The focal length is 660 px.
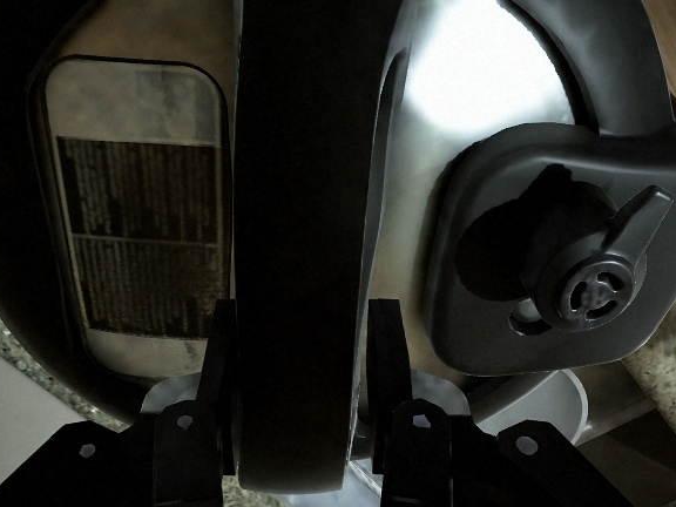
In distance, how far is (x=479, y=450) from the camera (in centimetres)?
12.8

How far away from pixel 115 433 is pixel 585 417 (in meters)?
0.654

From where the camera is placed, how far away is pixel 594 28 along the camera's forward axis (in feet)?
0.558

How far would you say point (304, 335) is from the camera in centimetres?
14.4

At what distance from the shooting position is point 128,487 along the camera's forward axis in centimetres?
12.0

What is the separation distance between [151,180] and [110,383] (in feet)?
0.273

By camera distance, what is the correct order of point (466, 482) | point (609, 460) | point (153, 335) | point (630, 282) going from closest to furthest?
point (466, 482)
point (630, 282)
point (153, 335)
point (609, 460)

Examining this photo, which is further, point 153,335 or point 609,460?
point 609,460

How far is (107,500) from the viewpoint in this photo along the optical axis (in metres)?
0.120

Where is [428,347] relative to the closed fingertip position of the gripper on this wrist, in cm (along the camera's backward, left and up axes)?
(-4.8, -3.7, -1.3)

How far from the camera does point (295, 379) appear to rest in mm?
150

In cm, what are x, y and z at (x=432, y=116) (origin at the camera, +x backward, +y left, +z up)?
(-17.4, -2.4, 3.6)

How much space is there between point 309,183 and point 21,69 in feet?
0.288

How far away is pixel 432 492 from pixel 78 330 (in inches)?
5.70

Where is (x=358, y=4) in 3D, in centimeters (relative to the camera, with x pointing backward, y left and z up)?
(-13.4, -0.4, 5.0)

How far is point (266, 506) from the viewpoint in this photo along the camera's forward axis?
0.721 m

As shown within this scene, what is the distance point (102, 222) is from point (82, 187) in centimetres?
1.2

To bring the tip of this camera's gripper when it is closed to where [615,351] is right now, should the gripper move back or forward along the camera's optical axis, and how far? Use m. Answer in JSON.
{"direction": "forward", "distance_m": 0.046}

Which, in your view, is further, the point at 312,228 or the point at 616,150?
the point at 616,150

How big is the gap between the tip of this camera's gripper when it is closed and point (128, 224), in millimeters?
63

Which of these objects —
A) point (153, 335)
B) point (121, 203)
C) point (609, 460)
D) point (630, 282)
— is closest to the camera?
point (630, 282)

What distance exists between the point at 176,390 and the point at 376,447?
0.044 metres

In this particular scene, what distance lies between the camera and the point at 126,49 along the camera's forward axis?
6.52 inches

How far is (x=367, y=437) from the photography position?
0.794 feet

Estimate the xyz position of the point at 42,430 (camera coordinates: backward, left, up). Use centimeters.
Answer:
(-59.0, 26.9, -16.1)

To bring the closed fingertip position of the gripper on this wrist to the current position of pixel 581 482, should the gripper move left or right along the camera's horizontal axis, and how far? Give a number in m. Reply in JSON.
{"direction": "right", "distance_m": 0.049}

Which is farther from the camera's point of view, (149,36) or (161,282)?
(161,282)
